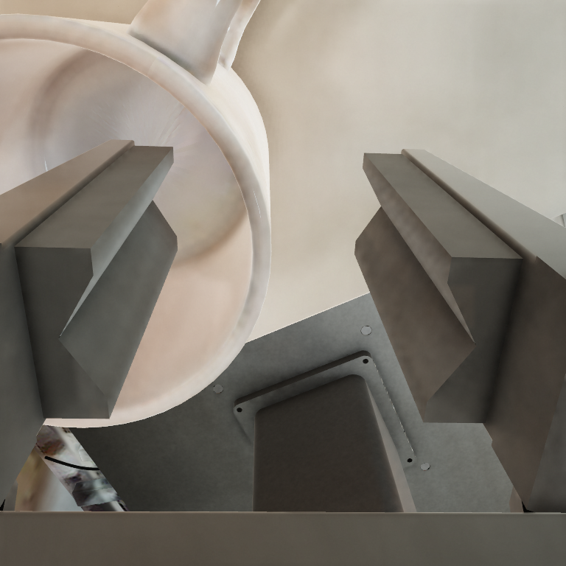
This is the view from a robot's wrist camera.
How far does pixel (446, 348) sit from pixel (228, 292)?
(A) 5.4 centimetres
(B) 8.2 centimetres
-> (B)
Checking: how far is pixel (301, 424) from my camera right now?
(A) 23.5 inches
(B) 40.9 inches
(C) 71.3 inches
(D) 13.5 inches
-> (A)
